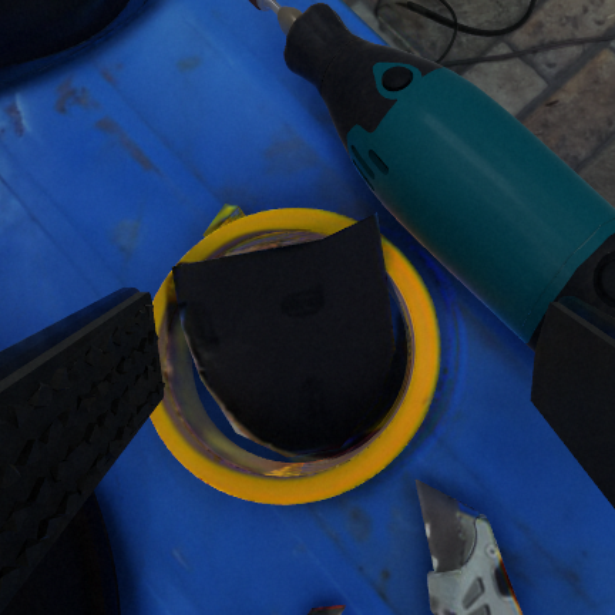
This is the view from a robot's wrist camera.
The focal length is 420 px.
Checking alignment with the yellow tape roll @ 244,469: does the arm go left or right?
left
Checking alignment with the folding utility knife @ 473,557: does the arm go left or right?
right
Checking alignment with point 459,153: does the arm go left or right?
right
